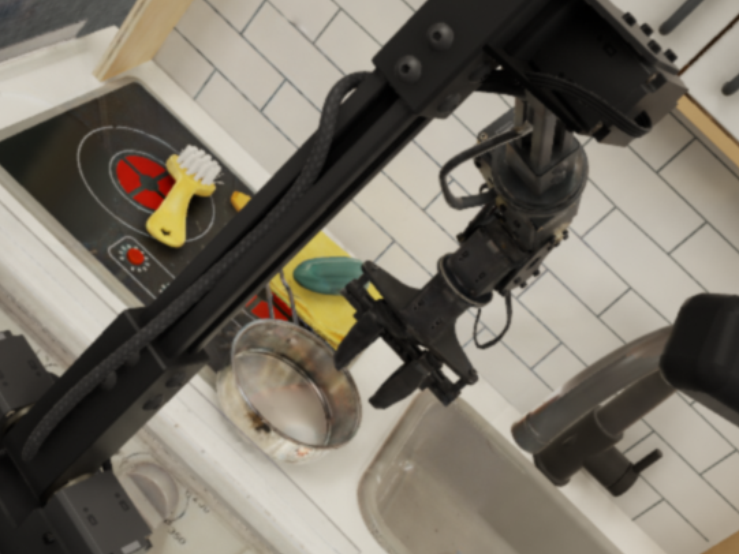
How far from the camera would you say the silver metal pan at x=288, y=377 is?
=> 29.3in
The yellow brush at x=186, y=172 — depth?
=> 31.1in
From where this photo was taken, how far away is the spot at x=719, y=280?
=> 31.3in
